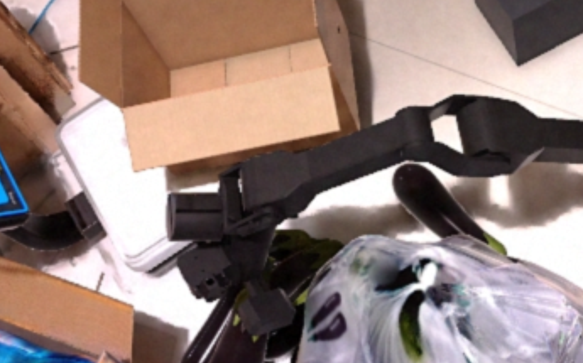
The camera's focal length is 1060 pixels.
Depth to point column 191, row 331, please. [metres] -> 1.57 metres.
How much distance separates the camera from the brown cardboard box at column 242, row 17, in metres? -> 1.56 metres.
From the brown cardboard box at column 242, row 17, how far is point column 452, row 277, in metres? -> 0.54 metres.
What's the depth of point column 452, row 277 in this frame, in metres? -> 1.25 metres.
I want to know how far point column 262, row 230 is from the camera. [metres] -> 1.23 metres.
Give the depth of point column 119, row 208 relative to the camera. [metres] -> 1.58 metres.
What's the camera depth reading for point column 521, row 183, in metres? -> 1.54 metres.
